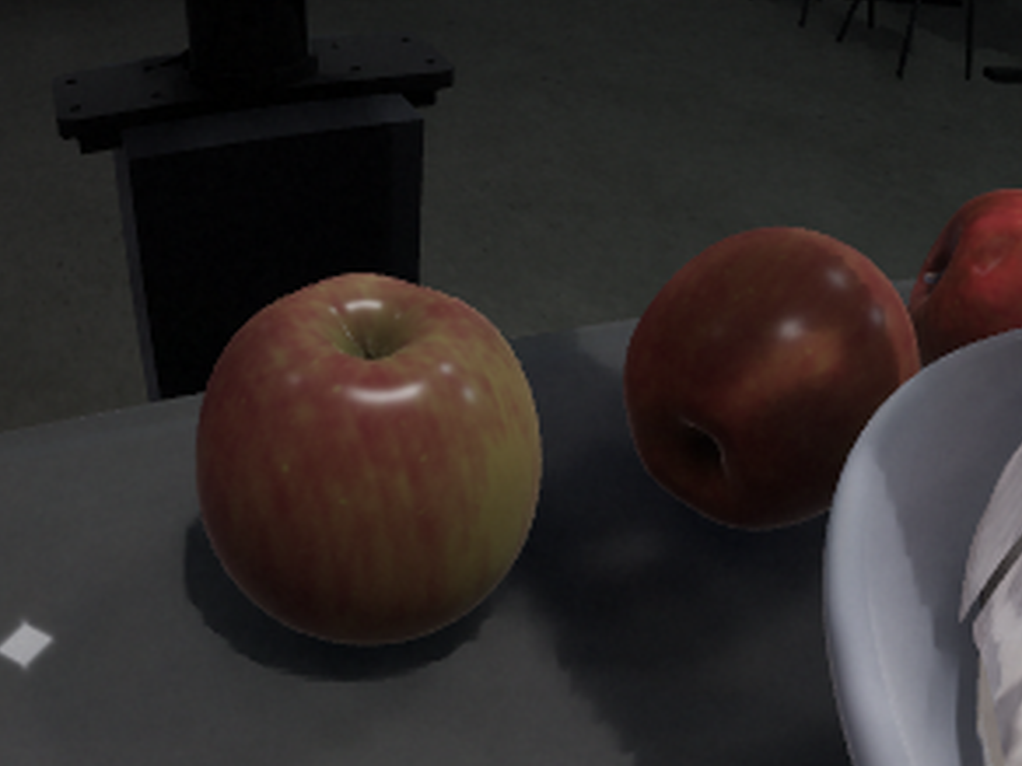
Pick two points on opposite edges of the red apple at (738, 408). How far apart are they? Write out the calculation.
Real span: about 7.8 cm
Opposite edges: (678, 500), (845, 245)
Span in the image = sqrt((845 - 678)^2 + (500 - 245)^2) = 305 px
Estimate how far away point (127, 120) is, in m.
0.47
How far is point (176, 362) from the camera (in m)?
0.53
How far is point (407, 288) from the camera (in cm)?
23.2
